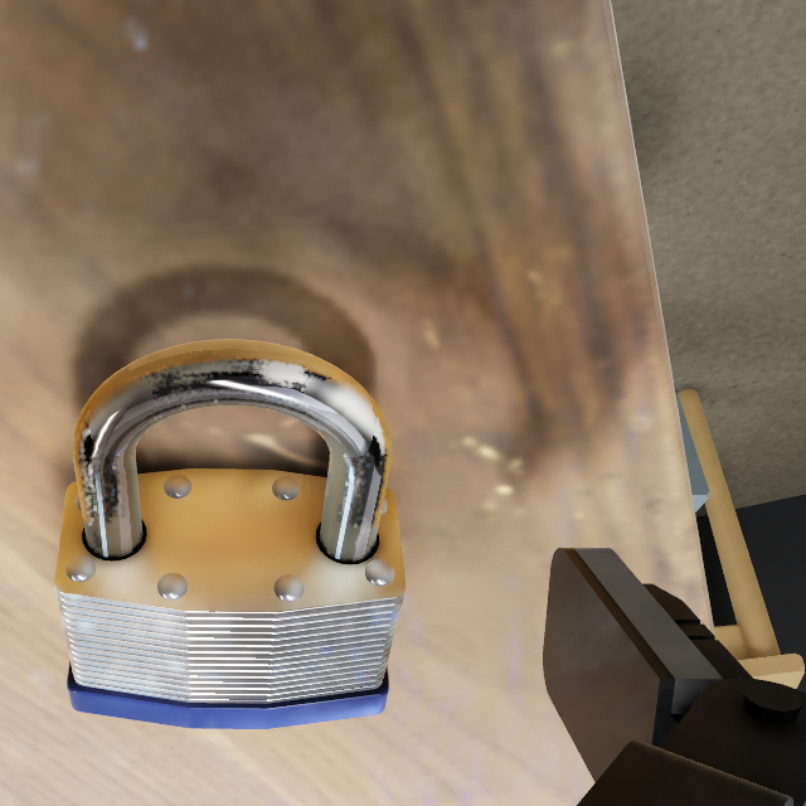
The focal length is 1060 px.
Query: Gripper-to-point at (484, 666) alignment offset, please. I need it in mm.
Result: Right 50 mm; down 43 mm.
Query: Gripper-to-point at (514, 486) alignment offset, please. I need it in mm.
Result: Right 43 mm; up 9 mm.
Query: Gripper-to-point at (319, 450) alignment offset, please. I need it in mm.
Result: Right 12 mm; up 17 mm.
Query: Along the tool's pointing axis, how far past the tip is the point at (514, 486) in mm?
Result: 17 mm.
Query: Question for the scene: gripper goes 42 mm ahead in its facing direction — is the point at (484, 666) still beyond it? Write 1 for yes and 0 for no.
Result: 1
